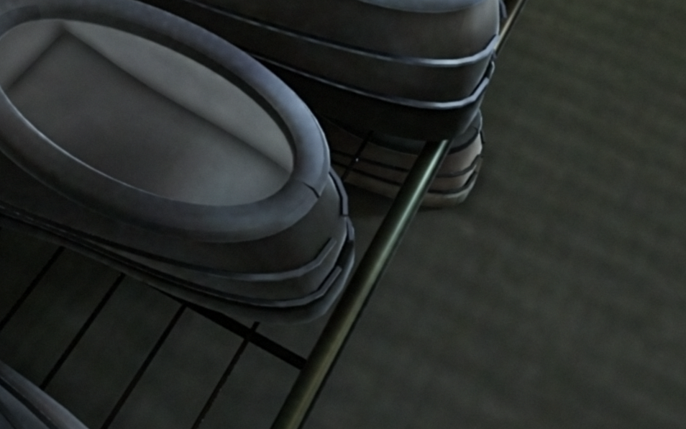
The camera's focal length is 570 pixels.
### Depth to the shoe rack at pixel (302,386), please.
about 20.7 cm

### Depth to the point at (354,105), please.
about 23.0 cm

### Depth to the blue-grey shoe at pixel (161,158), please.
about 20.9 cm

